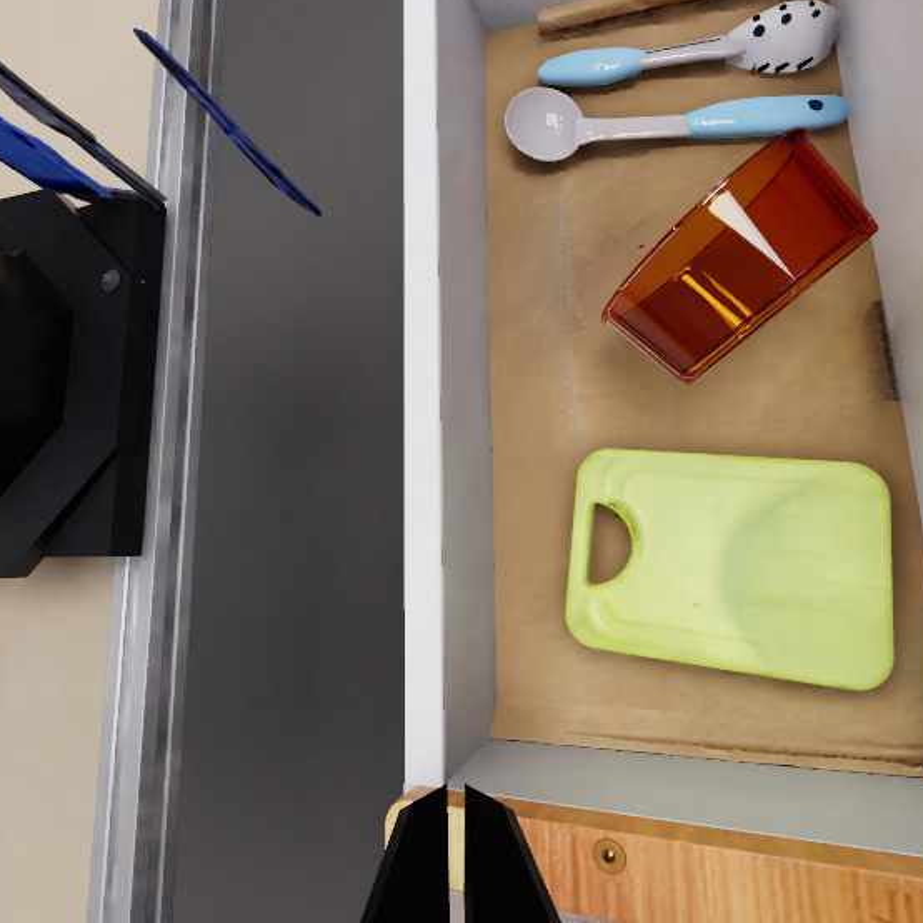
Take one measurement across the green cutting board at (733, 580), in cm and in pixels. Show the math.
Real size ≈ 7.8 cm
Edges: (726, 669), (745, 456)
Size in the image = √((745 - 726)² + (669 - 456)²) = 214 px
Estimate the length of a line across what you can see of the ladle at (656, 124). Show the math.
Real size ≈ 14.2 cm
Edges: (505, 124), (839, 124)
Size in the image = 839 - 505 = 334 px
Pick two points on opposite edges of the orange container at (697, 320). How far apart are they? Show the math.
Real size ≈ 3.9 cm
Edges: (691, 209), (777, 314)
Size in the image = √((777 - 691)² + (314 - 209)²) = 136 px
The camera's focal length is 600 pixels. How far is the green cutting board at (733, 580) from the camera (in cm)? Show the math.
Distance from the camera = focal length × real size / size in the image = 600 × 7.8 / 214 = 21.9 cm
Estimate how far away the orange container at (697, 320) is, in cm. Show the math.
Distance from the camera = focal length × real size / size in the image = 600 × 3.9 / 136 = 17.2 cm
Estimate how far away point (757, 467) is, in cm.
22.5
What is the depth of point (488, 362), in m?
0.268
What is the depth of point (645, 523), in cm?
23.2
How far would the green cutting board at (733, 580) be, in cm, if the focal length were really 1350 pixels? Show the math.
Distance from the camera = focal length × real size / size in the image = 1350 × 7.8 / 214 = 49.2 cm
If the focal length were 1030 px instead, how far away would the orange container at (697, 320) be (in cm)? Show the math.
Distance from the camera = focal length × real size / size in the image = 1030 × 3.9 / 136 = 29.5 cm
